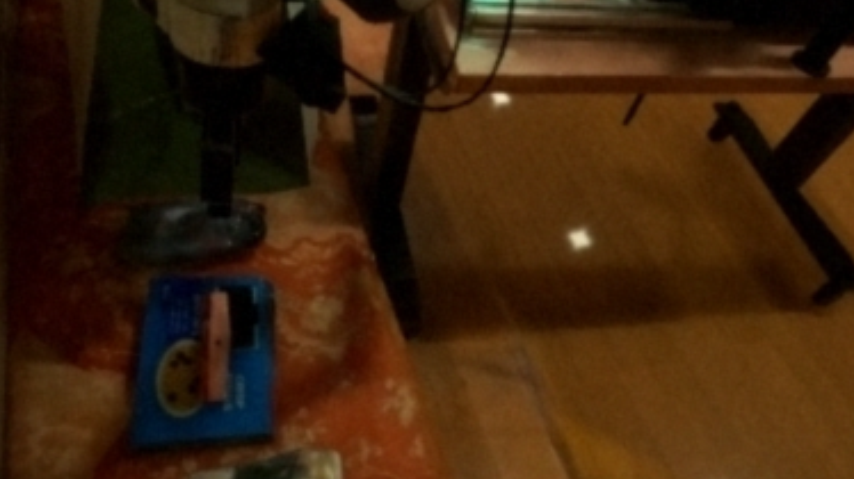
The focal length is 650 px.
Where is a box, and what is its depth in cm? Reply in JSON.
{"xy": [165, 398], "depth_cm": 67.6}
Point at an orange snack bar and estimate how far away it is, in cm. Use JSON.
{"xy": [213, 309], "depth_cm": 74.2}
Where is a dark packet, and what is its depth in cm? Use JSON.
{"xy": [202, 240], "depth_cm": 79.2}
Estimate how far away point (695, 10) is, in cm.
81.1
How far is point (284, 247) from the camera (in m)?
0.867
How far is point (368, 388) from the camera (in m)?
0.760
